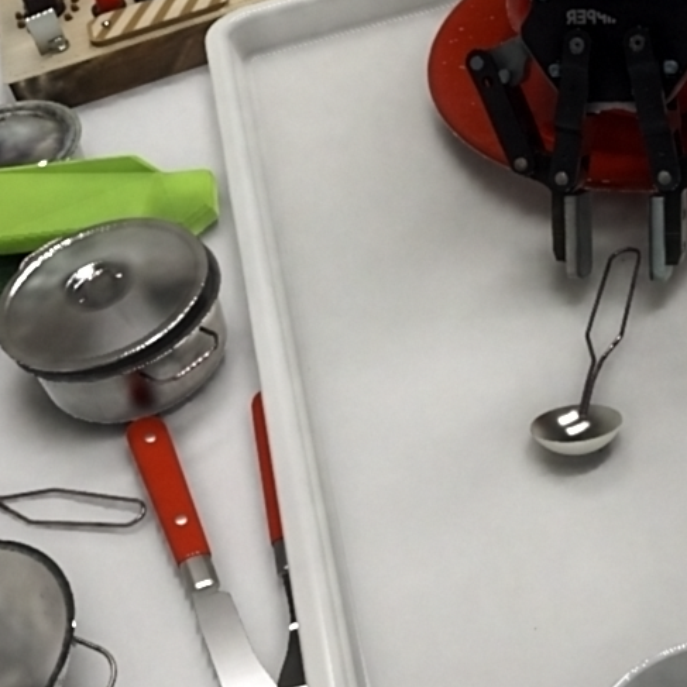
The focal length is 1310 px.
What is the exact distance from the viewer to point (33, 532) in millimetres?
574

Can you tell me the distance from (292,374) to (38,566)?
13.0 cm

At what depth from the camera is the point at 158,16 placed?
0.80 meters

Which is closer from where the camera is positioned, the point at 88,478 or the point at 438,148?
the point at 88,478

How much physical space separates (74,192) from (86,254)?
0.248 ft

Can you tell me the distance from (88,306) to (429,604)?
0.22 meters

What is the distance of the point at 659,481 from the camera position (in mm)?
505

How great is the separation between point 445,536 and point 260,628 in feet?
0.26

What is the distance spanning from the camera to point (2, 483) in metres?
0.60

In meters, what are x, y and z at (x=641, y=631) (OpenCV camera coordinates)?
(0.106, 0.102, 0.462)

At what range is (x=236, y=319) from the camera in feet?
2.10

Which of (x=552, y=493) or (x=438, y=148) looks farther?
(x=438, y=148)

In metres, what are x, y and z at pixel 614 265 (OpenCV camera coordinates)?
(0.126, -0.036, 0.597)

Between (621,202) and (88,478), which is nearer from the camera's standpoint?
(88,478)

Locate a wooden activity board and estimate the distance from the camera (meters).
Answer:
(59, 6), 0.845 meters

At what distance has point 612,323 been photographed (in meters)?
0.57

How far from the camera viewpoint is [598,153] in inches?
24.98

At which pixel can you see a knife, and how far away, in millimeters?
[188,545], 535 millimeters

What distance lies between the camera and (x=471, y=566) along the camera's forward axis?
500mm
